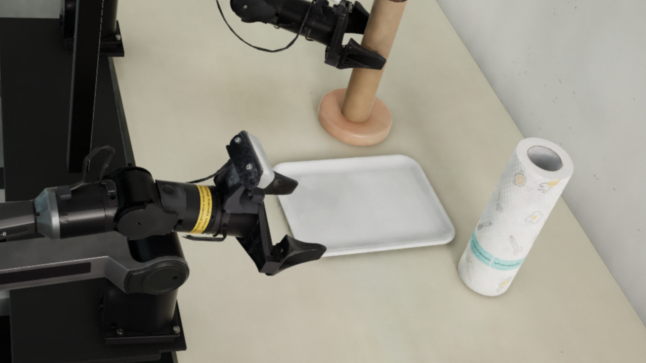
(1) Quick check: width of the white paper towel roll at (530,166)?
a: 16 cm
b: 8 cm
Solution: b: 8 cm
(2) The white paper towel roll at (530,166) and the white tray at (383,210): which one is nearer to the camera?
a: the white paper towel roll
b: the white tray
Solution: a: the white paper towel roll
